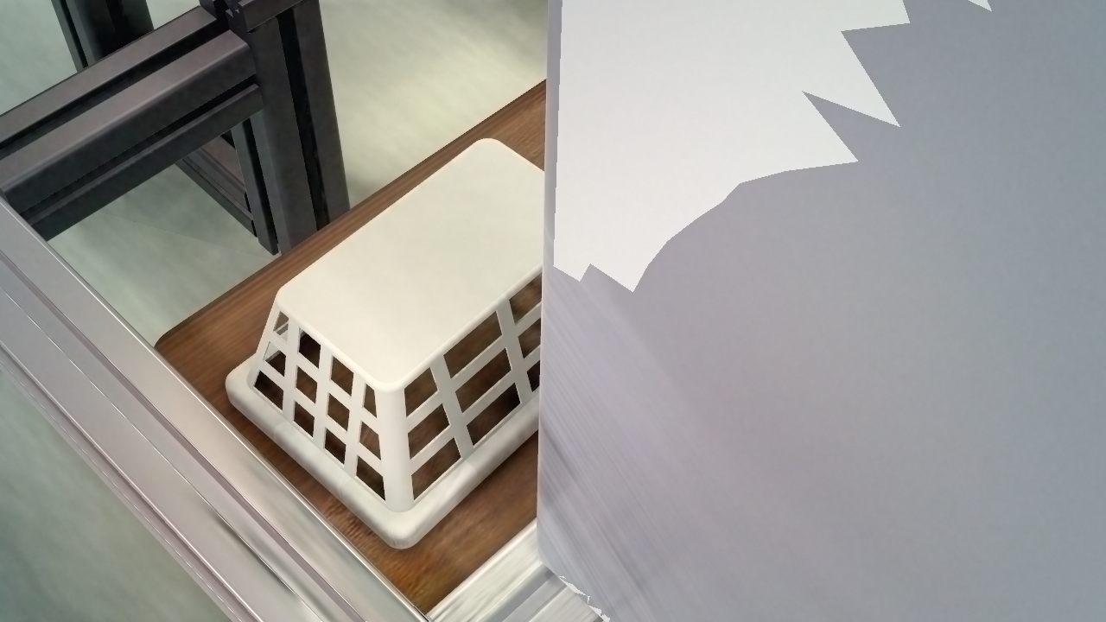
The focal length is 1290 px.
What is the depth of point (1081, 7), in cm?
15.3
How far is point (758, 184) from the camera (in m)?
0.22
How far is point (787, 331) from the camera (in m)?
0.24
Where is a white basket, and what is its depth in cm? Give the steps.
Location: (453, 263)
Edge pixels: (344, 240), (528, 437)
Apparent span = √((528 - 344)² + (437 - 240)²) = 270 px
Physical span ≈ 10.0 cm
Distance = focal length · physical span / apparent span = 1290 · 10.0 / 270 = 47.8 cm
